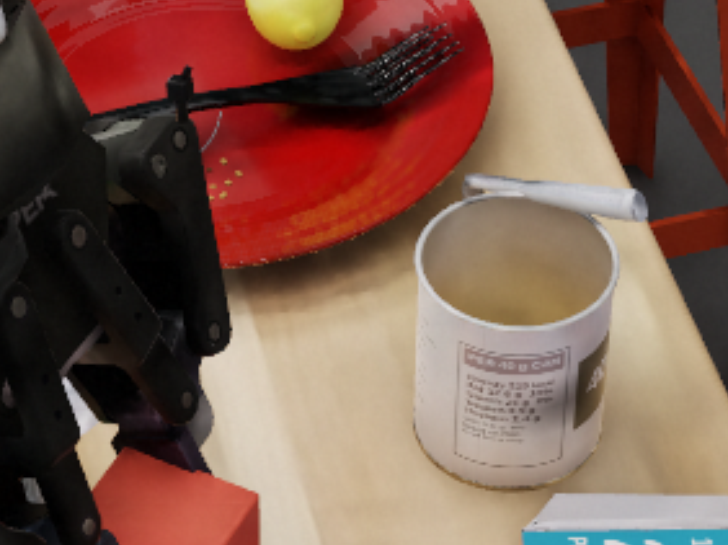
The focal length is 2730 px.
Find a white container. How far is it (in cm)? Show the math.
Position in the image: (535, 391)
Edge pixels: (502, 490), (537, 181)
Size in pixels = √((537 − 502)² + (490 − 181)²) = 311 px
Real size ≈ 11.9 cm
Depth = focal length × real size / size in pixels = 2730 × 11.9 / 311 = 104.5 cm
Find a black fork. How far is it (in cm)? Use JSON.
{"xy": [303, 86], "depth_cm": 120.3}
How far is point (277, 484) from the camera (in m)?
1.06
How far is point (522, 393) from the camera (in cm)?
101.7
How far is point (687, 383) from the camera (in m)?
1.09
